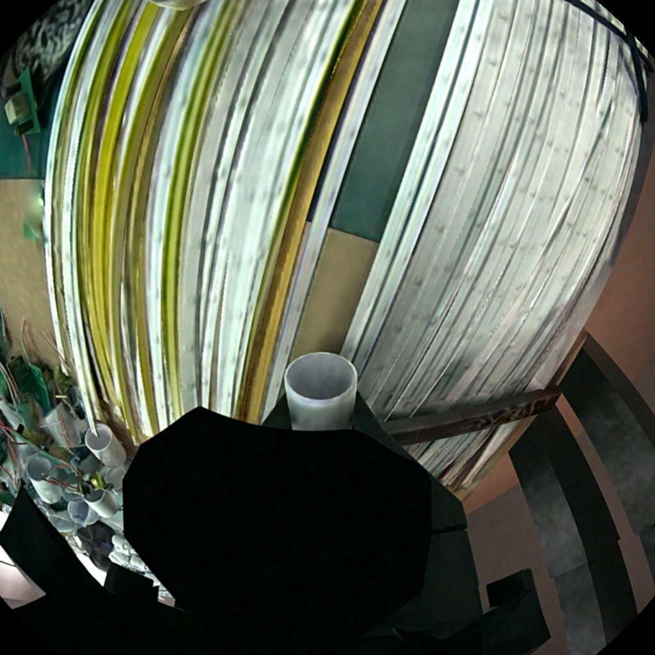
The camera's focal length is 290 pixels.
**Give me the range from the camera to the white strip located at (x=409, y=183).
(A) 2 inches
(B) 4 inches**
B

**How far is it from the white strip located at (x=409, y=183) over to the spot at (x=464, y=469)?
(A) 30 inches
(B) 55 inches
(C) 9 inches
(D) 16 inches**
C

**What's the extra depth of the spot at (x=580, y=350) beyond the spot at (x=269, y=217)?
(A) 4 inches
(B) 8 inches
(C) 16 inches**
A

**Does the spot at (x=66, y=454) sit beyond the 3 inches mark from the camera?
(A) No
(B) Yes**
B

**Looking at this photo, what's the depth of the spot at (x=464, y=469)?
(A) 8 inches
(B) 14 inches**
A

**What depth would a depth sensor at the camera report for the spot at (x=142, y=334)?
(A) 3 inches
(B) 5 inches
(C) 2 inches**
B

**Tell me the distance between the spot at (x=66, y=454) and the spot at (x=580, y=350).
(A) 18 inches
(B) 46 inches
(C) 29 inches
(D) 75 inches**
A

